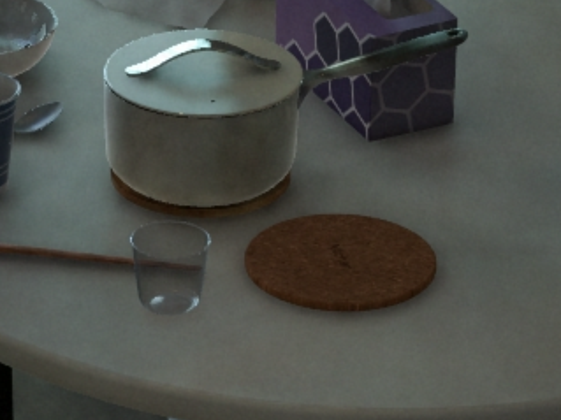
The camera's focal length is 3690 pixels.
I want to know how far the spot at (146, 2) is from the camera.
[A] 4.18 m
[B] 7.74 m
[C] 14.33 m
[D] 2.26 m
A
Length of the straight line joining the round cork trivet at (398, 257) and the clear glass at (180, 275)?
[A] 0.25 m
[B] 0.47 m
A
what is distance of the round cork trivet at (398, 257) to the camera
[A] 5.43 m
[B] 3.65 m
B
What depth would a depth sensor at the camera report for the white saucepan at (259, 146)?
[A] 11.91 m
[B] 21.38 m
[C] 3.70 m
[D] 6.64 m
C
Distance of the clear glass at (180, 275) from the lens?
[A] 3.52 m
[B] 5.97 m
A
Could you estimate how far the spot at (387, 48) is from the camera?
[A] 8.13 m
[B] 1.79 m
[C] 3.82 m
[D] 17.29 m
C
